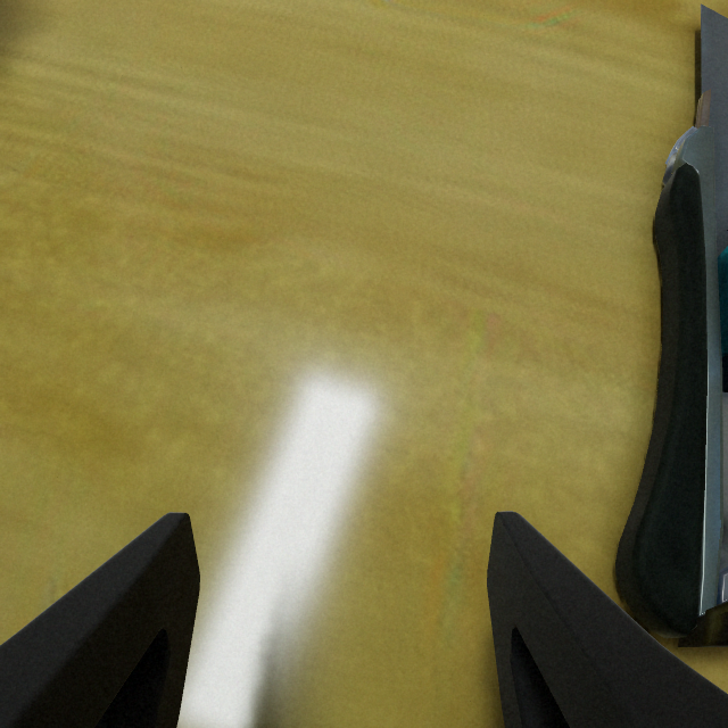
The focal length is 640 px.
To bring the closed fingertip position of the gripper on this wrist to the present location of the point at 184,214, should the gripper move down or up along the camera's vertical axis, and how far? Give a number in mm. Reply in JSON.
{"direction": "up", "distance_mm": 67}

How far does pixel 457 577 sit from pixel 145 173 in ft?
0.447

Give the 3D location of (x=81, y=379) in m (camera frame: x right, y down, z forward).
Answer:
(-0.068, 0.004, 0.154)

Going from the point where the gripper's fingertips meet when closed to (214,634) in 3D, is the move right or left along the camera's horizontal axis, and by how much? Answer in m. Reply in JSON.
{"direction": "left", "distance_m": 0.028}

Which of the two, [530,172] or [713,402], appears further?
[530,172]

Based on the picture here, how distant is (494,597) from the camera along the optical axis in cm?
8.8

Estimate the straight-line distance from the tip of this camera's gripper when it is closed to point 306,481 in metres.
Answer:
0.054

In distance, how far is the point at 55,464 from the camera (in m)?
0.145

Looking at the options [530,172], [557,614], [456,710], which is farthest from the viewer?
[530,172]

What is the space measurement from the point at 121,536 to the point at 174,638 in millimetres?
65

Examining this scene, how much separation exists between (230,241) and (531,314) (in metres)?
0.081

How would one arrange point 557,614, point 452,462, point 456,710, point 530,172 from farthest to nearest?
point 530,172 → point 452,462 → point 456,710 → point 557,614

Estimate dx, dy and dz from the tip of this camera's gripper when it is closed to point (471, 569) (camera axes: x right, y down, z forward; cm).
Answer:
(2.6, 1.8, 4.5)

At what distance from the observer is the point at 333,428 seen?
14.9cm

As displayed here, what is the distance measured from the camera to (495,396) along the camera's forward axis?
15.2 centimetres

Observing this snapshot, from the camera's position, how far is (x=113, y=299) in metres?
0.163

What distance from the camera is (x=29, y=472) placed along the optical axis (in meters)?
0.144

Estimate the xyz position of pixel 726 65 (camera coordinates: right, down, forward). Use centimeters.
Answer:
(10.7, -8.8, 18.8)

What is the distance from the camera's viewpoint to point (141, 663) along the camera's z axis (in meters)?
0.078

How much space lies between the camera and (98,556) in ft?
0.448

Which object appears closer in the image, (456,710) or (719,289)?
(456,710)

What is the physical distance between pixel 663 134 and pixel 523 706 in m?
0.170

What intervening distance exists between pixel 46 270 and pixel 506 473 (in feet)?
0.419

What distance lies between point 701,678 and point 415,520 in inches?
3.58

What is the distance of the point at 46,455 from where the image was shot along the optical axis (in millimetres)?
146

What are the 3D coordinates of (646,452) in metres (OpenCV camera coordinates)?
(0.065, 0.020, 0.147)
